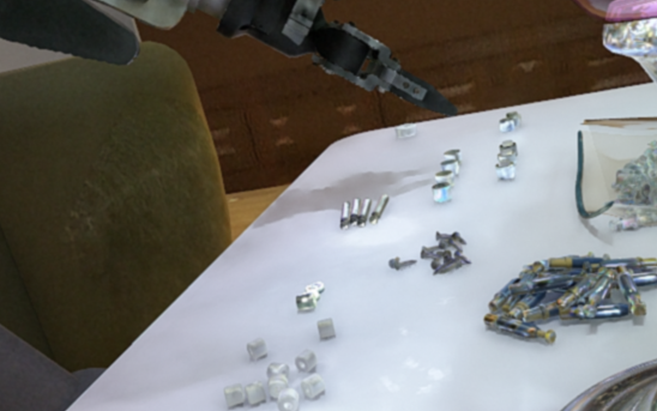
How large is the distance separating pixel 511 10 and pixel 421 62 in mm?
329

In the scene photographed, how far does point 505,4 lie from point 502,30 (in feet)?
0.264

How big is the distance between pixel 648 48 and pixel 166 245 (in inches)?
53.54

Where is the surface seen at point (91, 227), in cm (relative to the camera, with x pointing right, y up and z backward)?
(-42.4, -3.9, -134.3)

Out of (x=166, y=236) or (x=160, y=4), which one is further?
(x=166, y=236)

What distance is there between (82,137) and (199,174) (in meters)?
0.293

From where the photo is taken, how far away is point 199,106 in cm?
160.5

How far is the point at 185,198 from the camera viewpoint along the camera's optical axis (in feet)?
4.919

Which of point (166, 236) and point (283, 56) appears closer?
point (166, 236)

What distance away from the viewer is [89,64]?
136.1cm

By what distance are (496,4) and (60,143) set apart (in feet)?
4.896

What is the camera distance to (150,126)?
1428 millimetres

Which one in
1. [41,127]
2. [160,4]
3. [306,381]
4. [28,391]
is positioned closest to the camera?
[306,381]

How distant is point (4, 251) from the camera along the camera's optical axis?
1.351 m

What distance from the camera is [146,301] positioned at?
1412 mm

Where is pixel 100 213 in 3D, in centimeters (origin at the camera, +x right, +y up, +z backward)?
(-40.9, -1.6, -134.1)

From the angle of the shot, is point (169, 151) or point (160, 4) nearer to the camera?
point (160, 4)

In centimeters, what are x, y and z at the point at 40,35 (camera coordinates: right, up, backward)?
(-6.5, 3.8, -17.0)

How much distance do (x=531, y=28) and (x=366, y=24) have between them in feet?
1.747

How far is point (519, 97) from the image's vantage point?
236.1 cm

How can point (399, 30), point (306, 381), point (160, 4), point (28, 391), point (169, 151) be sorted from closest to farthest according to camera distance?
1. point (306, 381)
2. point (160, 4)
3. point (28, 391)
4. point (169, 151)
5. point (399, 30)

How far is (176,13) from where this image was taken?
56.3 centimetres

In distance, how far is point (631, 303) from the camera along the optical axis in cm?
33.5
